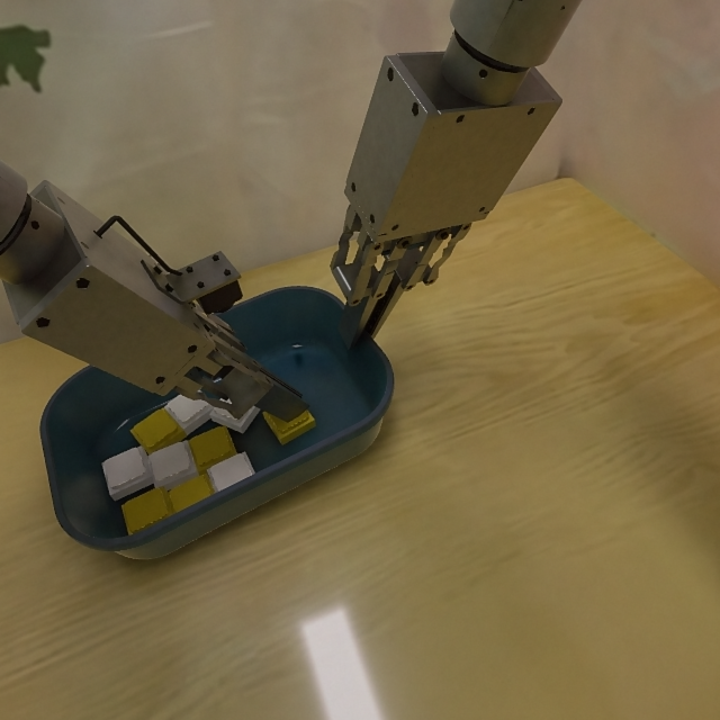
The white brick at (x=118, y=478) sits 39 centimetres from the camera.
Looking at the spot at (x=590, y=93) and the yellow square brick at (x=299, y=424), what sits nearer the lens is the yellow square brick at (x=299, y=424).
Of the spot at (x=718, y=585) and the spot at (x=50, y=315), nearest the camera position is the spot at (x=50, y=315).
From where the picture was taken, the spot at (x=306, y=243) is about 57 centimetres away.
